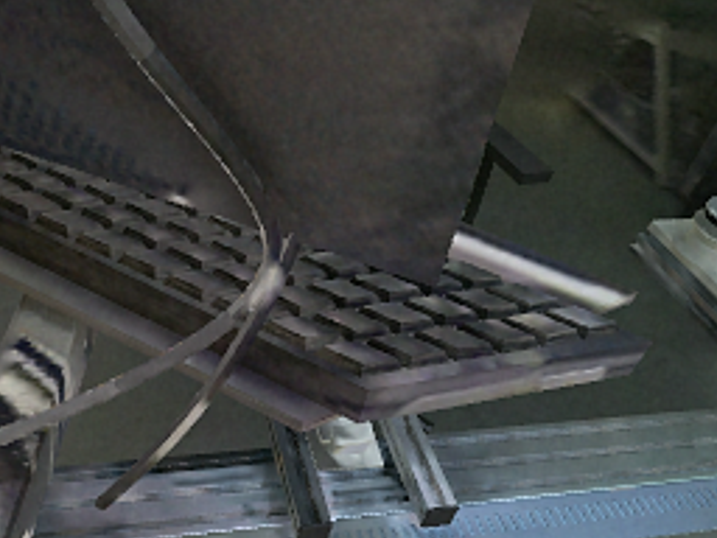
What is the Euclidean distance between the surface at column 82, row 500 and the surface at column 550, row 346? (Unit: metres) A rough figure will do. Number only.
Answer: 0.48
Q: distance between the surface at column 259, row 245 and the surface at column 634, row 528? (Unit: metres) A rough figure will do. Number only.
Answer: 0.59
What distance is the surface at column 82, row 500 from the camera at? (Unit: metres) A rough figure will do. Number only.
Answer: 0.56
